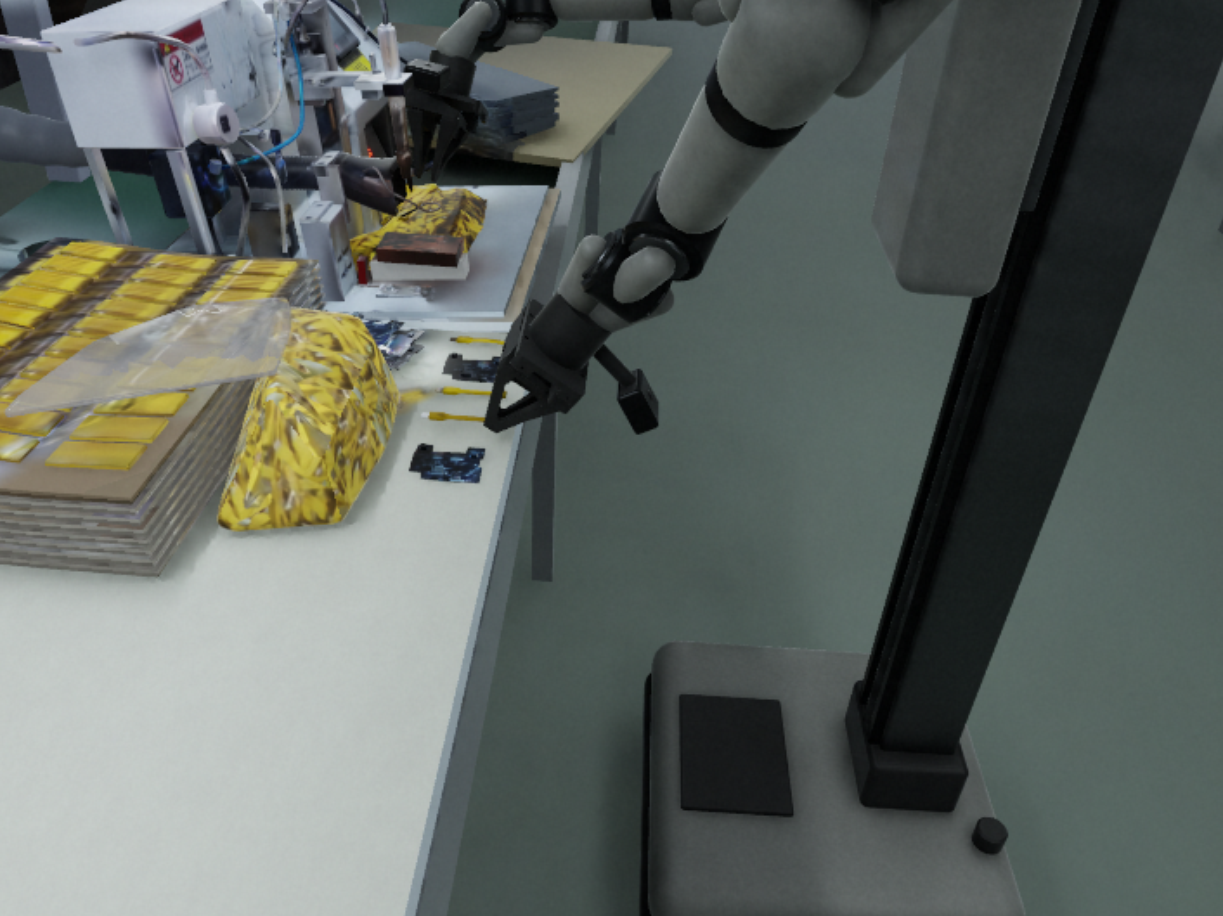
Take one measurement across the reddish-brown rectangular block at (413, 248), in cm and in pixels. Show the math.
Physical size: about 9.1 cm
Edges: (377, 246), (462, 252)
Size in pixels = sqrt((462 - 377)^2 + (252 - 246)^2) = 85 px
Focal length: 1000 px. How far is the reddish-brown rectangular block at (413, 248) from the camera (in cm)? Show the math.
Depth = focal length * physical size / size in pixels = 1000 * 9.1 / 85 = 107.1 cm
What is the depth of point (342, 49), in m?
1.172
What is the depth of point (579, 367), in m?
0.835
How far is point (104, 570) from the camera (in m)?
0.721
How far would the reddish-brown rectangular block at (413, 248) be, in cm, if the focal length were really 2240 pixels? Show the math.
Depth = focal length * physical size / size in pixels = 2240 * 9.1 / 85 = 239.8 cm
